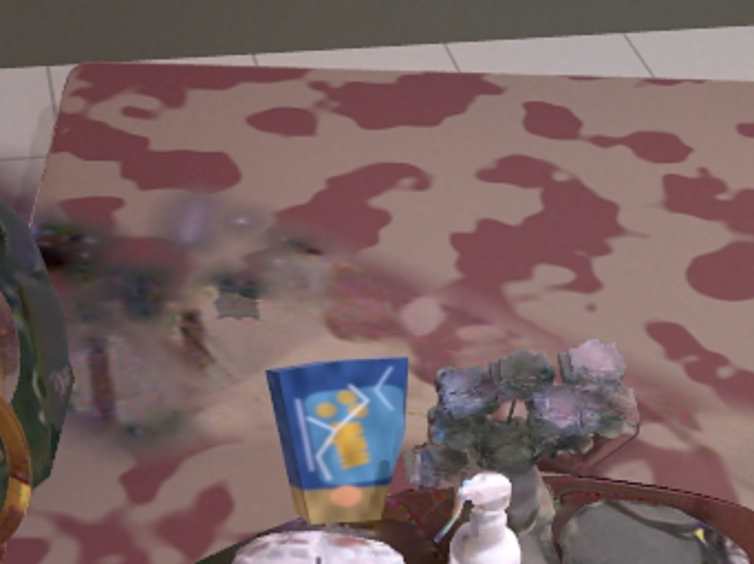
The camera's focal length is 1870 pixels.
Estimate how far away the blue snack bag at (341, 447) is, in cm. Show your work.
True span ≈ 11.8 cm
Endpoints: (336, 361), (346, 521)
Span in pixels = sqrt((346 - 336)^2 + (521 - 361)^2) = 160 px
Depth = focal length * true span / span in pixels = 1870 * 11.8 / 160 = 137.9 cm
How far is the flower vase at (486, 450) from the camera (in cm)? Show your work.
True span ≈ 17.8 cm
Endpoints: (405, 470), (639, 415)
Span in pixels = sqrt((639 - 405)^2 + (470 - 415)^2) = 240 px
Depth = focal length * true span / span in pixels = 1870 * 17.8 / 240 = 138.7 cm
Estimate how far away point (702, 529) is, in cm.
142.8
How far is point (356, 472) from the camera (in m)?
1.390
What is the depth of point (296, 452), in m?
1.377
